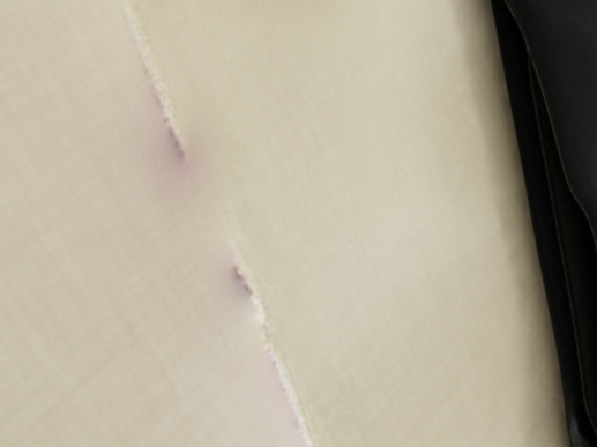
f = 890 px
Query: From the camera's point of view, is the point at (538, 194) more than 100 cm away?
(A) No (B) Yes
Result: (A) No
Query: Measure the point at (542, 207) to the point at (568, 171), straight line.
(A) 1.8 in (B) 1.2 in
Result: (A) 1.8 in
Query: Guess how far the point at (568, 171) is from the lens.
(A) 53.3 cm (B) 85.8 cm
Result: (A) 53.3 cm
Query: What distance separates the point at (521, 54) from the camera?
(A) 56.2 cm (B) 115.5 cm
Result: (A) 56.2 cm
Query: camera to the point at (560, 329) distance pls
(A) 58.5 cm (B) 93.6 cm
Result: (A) 58.5 cm
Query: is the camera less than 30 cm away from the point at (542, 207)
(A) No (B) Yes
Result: (A) No
